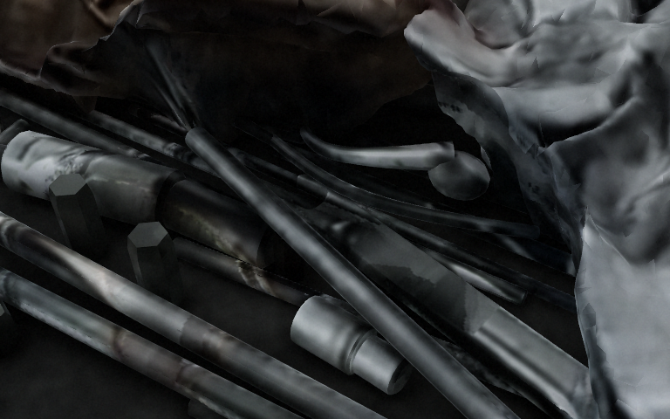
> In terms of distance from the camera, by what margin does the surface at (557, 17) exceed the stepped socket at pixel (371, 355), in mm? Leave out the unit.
40
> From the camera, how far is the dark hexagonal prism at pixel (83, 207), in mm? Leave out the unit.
222
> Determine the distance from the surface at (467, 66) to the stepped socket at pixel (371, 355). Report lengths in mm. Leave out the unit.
96
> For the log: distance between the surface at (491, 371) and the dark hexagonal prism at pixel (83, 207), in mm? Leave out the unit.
138
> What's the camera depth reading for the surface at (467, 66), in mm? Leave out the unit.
218
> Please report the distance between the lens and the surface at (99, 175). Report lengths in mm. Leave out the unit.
241
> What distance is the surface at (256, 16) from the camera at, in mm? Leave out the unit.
208
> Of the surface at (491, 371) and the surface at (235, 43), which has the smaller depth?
surface at (491, 371)
